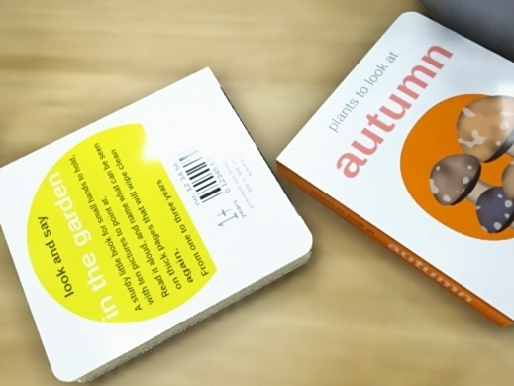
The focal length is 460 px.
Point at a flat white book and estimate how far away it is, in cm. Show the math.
Pixel: (139, 230)
Edge pixels: (22, 285), (267, 163)
Size in pixels = √((267 - 22)² + (285 - 163)²) = 274 px
Actual size ≈ 9.9 cm
Depth = focal length × actual size / size in pixels = 460 × 9.9 / 274 = 16.6 cm
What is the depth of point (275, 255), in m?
0.16
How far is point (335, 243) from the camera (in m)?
0.18
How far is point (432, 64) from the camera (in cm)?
18.7
